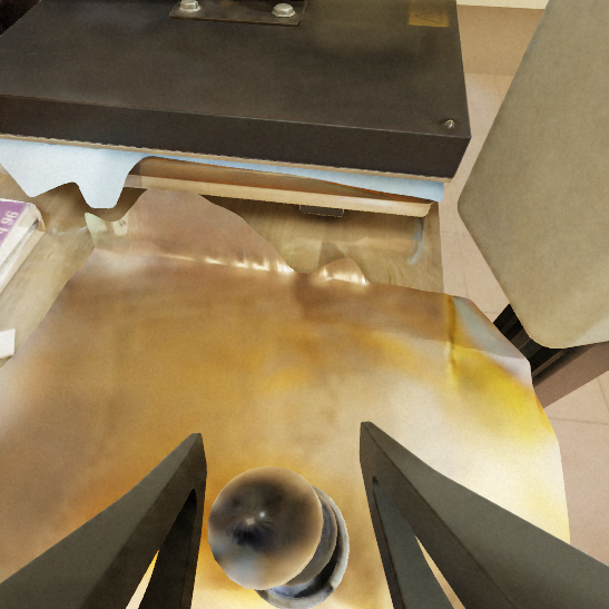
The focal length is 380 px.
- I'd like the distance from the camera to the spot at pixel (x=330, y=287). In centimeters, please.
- 32.3 centimeters
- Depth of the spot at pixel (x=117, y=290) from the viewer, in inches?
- 12.5 inches
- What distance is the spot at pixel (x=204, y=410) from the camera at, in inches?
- 10.3 inches
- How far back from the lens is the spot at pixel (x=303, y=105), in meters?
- 0.259 meters
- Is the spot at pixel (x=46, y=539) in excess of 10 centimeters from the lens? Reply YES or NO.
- YES
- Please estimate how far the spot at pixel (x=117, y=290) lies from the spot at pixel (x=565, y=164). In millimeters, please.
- 335 millimeters
